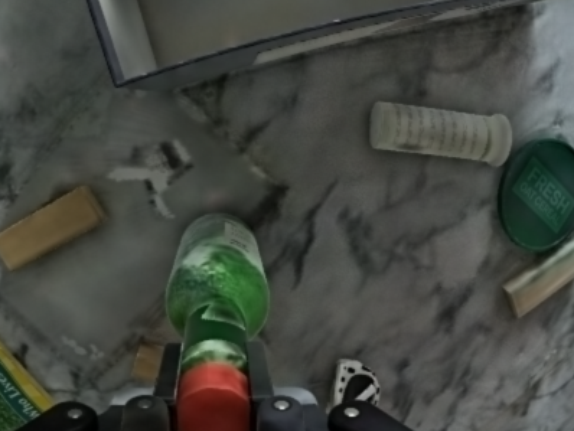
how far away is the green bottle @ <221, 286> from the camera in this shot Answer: 197 mm
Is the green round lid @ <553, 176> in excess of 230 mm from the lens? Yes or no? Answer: yes
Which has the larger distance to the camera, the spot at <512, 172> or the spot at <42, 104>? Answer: the spot at <512, 172>
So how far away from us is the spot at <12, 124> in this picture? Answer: 273 mm
